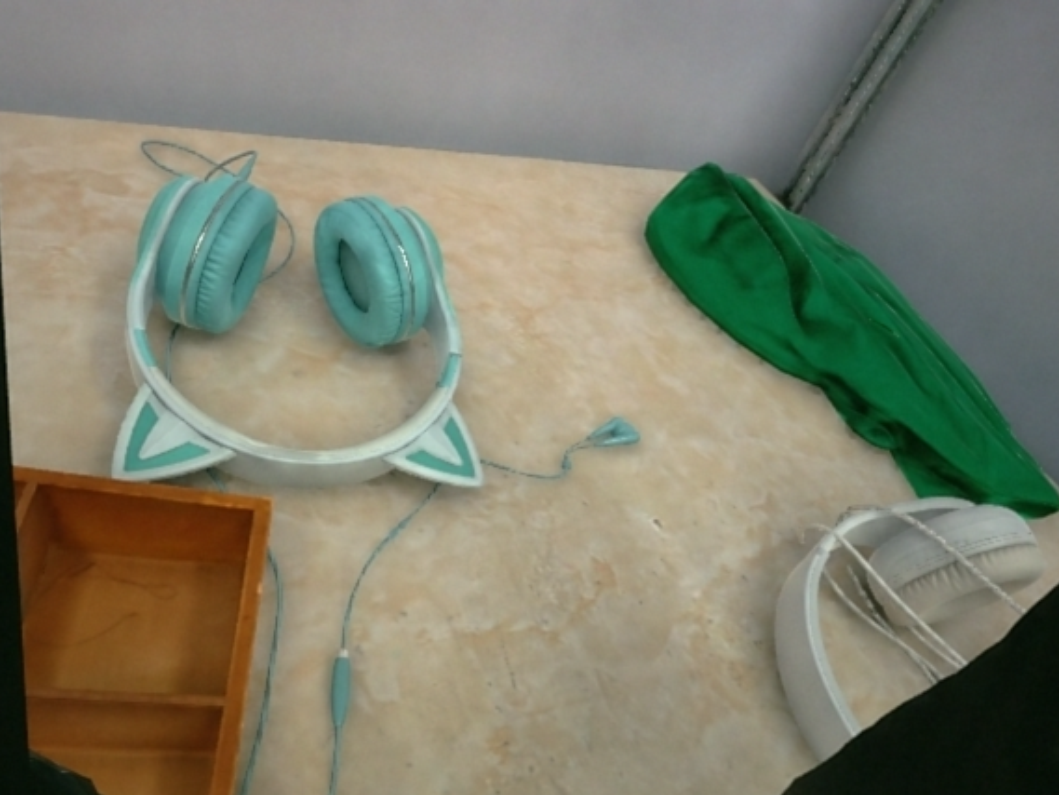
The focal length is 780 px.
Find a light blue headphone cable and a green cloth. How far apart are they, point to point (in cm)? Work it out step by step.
Light blue headphone cable: pixel (343, 686), depth ≈ 32.9 cm
Green cloth: pixel (819, 341), depth ≈ 59.2 cm
Offset across the image ≈ 36.2 cm
Depth offset = 59.2 − 32.9 = 26.3 cm
Distance = √(offset across the image² + depth offset²) = √(36.2² + 26.3²) = 44.7 cm
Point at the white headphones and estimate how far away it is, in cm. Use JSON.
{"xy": [927, 591], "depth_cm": 41.1}
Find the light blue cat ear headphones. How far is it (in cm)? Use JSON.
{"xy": [233, 231], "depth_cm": 40.0}
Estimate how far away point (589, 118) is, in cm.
71.6
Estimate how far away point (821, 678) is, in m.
0.367
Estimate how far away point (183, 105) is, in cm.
57.5
